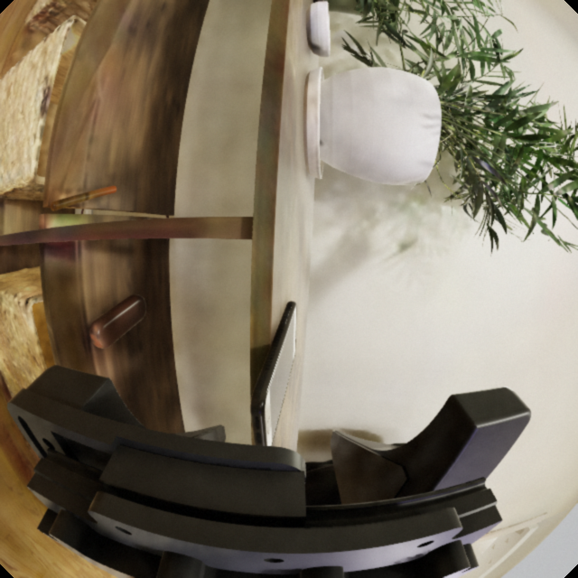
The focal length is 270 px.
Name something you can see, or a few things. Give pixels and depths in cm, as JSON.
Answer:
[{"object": "small white bowl", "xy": [315, 41], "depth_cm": 25.6}, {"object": "glasses case", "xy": [119, 314], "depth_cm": 39.6}, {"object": "white disc", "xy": [309, 97], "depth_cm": 26.2}, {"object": "green plant", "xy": [386, 114], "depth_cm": 25.0}, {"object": "red-tipped stick", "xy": [57, 205], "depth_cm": 24.9}]

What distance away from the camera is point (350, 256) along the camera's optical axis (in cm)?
54.6

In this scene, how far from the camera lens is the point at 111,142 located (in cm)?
32.9

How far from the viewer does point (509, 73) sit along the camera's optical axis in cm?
32.2

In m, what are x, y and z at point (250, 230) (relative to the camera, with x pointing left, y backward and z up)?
(0.028, -0.198, 0.043)

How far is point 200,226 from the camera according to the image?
7.99 inches

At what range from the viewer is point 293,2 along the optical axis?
0.529ft

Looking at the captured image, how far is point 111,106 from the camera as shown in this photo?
0.302m

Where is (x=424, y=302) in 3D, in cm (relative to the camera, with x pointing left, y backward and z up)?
(-29.1, -53.9, -3.0)

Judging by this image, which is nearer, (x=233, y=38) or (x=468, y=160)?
(x=468, y=160)

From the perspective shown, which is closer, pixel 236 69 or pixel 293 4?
pixel 293 4

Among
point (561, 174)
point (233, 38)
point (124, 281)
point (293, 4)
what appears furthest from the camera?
point (233, 38)

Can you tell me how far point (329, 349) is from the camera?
59.0 cm

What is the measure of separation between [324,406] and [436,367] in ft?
0.932

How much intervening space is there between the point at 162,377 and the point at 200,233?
49.9 cm

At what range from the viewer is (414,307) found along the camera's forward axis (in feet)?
1.785

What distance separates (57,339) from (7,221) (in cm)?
40.7

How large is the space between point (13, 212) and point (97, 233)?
0.508 meters
